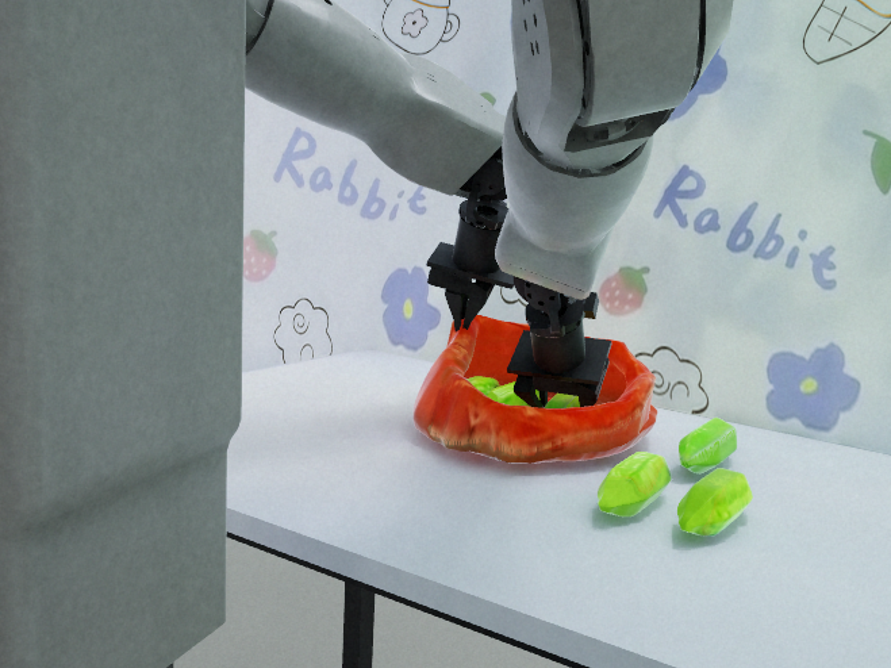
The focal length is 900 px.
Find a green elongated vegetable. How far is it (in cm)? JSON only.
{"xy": [709, 440], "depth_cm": 93.5}
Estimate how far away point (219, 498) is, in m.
0.51
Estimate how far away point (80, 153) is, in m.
0.37
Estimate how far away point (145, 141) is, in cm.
40.5
